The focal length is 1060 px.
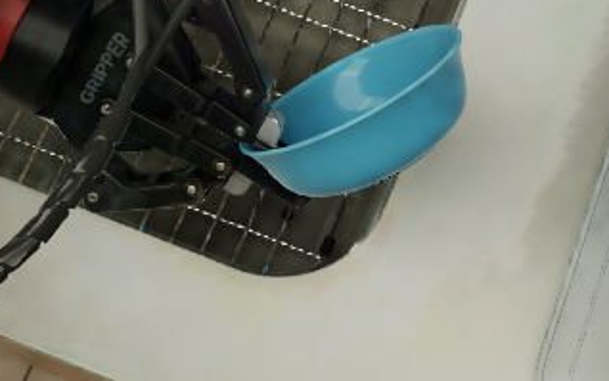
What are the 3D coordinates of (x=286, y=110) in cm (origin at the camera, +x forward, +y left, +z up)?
(54.6, 0.9, 4.1)

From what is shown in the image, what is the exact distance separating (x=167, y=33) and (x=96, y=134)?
4.4 cm

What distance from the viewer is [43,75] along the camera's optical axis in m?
0.47

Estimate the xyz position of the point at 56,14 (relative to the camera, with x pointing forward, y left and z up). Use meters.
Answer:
(0.470, 0.106, 0.076)

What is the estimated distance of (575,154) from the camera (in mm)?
672

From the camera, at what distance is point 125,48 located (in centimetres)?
49.2

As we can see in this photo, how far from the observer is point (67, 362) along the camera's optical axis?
0.64 metres

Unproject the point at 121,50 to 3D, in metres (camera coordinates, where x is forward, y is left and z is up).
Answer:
(0.493, 0.083, 0.063)

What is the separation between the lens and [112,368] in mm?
634

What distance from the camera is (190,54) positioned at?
1.628 feet

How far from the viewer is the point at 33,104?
490mm

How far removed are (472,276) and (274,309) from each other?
124 millimetres

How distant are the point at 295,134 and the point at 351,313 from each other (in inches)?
5.78

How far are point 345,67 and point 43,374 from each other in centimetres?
112.0

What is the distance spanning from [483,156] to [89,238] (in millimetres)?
251

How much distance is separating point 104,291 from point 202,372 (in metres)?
0.08

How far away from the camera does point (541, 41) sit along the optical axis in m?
0.69

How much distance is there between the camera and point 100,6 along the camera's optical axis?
0.48 metres
